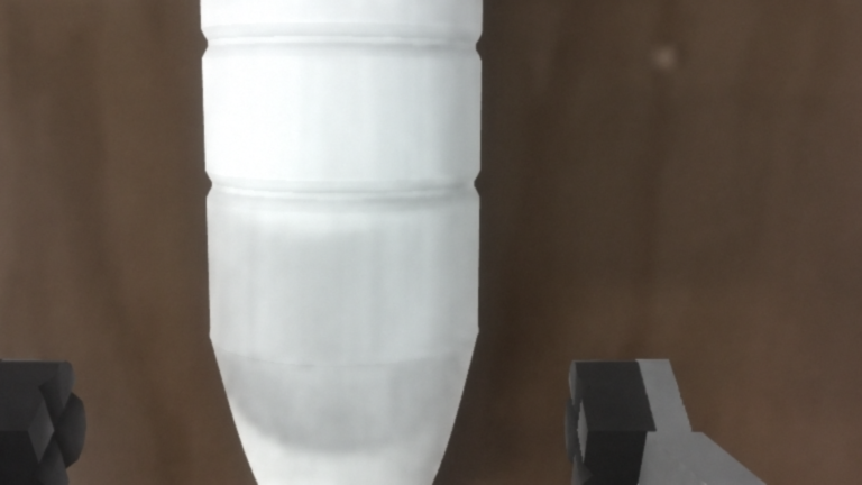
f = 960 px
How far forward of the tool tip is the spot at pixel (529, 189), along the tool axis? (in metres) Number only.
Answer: 0.062
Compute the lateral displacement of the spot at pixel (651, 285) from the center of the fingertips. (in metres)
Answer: right: 0.065
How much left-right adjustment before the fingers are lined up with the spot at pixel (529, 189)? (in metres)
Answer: right: 0.038
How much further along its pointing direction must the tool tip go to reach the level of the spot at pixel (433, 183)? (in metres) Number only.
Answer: 0.026
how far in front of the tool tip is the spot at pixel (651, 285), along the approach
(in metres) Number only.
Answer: 0.053
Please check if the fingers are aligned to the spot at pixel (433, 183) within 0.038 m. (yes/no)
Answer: yes
